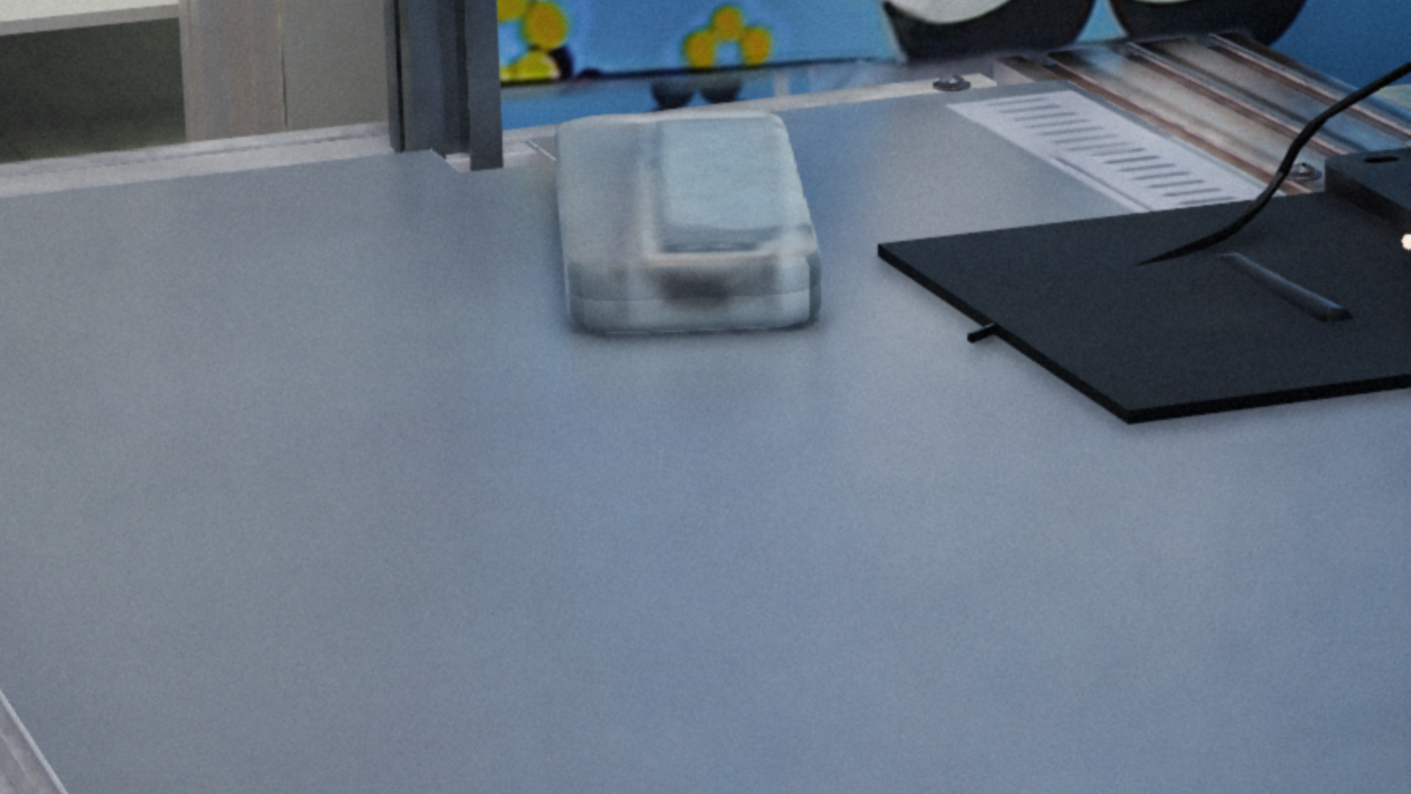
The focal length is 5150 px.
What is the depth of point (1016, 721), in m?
1.108
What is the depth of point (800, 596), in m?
1.193
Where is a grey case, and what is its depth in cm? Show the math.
Position in the image: (667, 186)
Edges: (560, 226), (809, 216)
Apparent size = √((809 − 560)² + (226 − 216)²) = 249 px
True size ≈ 7.0 cm
Depth = focal length × true size ÷ apparent size = 5150 × 7.0 ÷ 249 = 144.8 cm
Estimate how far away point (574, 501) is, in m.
1.268
